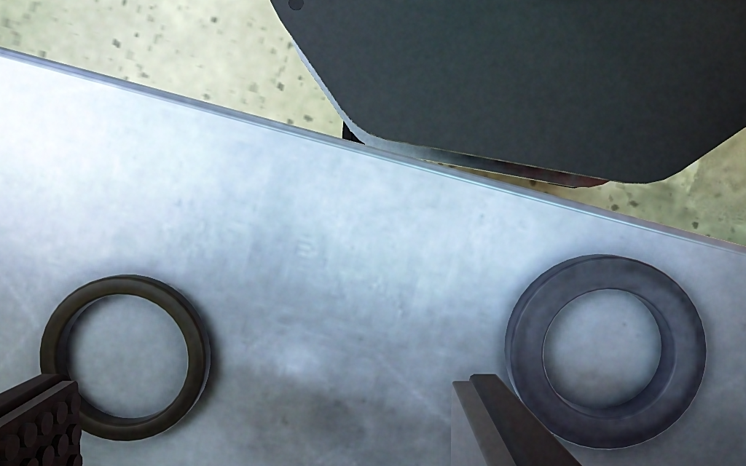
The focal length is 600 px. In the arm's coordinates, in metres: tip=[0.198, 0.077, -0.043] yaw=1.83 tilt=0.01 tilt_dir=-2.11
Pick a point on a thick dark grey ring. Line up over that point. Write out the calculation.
Thick dark grey ring: at (680, 314)
Spot straight below the gripper: (299, 373)
Offset right in the image ≈ 0.080 m
Offset up in the image ≈ 0.014 m
Image right, in the arm's axes = (cos(yaw), sin(yaw)) = (cos(1.83), sin(1.83)) = (-0.256, 0.967)
Image up, in the arm's axes = (-sin(yaw), cos(yaw)) = (-0.967, -0.256)
Move = offset right · image right + offset up · image up = 0.080 · (-0.256, 0.967) + 0.014 · (-0.967, -0.256) = (-0.034, 0.074) m
Goal = tip + move = (0.198, 0.077) + (-0.034, 0.074) = (0.164, 0.151) m
Distance to move = √((-0.034)² + 0.074²) = 0.081 m
Lined up before moving (within 0.02 m)? 0.081 ≥ 0.02, so no
